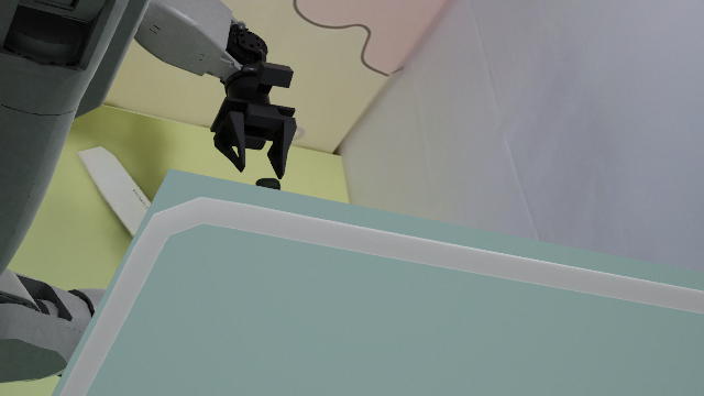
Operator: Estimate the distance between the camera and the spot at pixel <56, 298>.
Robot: around 1.48 m
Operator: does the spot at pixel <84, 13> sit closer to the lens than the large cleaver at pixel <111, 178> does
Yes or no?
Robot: yes
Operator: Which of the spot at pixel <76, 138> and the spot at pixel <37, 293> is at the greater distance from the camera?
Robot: the spot at pixel <76, 138>
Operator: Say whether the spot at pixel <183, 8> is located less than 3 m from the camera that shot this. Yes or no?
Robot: yes
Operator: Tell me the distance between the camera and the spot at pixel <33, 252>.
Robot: around 2.03 m
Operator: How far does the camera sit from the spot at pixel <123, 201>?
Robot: around 2.17 m
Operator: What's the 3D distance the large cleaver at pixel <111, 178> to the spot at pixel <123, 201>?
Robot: around 0.05 m
